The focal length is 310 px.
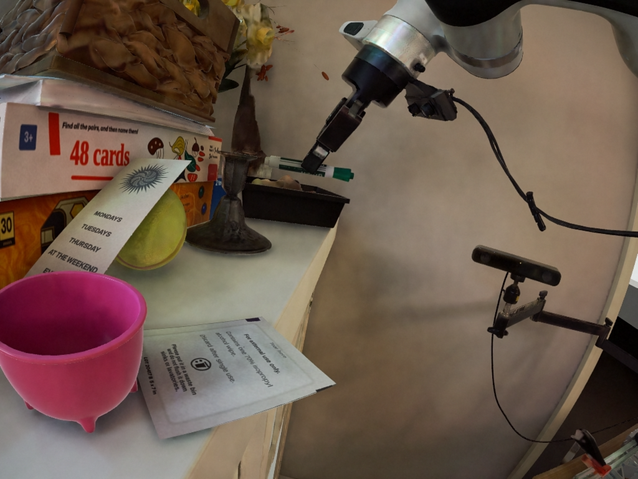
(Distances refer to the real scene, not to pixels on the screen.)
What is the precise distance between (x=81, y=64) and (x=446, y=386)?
97.1 cm

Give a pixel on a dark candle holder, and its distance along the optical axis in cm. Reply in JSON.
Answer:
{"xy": [223, 231], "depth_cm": 28.6}

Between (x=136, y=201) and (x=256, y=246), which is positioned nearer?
(x=136, y=201)

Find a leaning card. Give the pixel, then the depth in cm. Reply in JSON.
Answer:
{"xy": [93, 230], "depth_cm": 14.2}

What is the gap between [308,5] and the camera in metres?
0.63

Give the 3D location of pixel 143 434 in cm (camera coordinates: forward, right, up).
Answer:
(7.6, -5.7, -6.3)

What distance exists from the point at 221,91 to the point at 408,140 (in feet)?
1.46

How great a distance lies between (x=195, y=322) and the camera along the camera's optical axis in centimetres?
15.4

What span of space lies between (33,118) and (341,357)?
2.644 ft

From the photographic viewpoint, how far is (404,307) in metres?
0.74

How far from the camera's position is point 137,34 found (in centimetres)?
15.6

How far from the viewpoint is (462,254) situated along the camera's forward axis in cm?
69.5

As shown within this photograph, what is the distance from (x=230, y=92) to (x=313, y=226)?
0.46 metres

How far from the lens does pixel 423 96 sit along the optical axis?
353mm

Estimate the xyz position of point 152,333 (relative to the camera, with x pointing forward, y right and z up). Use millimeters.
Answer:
(126, -77, -43)

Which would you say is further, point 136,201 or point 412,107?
point 412,107

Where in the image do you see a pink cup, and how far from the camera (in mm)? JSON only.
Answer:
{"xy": [85, 335], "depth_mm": 100}

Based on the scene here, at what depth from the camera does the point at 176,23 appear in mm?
187

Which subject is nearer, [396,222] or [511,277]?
[511,277]

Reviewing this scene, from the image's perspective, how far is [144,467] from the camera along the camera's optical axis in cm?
6.4

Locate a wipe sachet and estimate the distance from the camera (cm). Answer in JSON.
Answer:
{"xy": [176, 384], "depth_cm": 9.9}

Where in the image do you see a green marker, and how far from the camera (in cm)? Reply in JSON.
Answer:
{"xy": [291, 162], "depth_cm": 41.0}
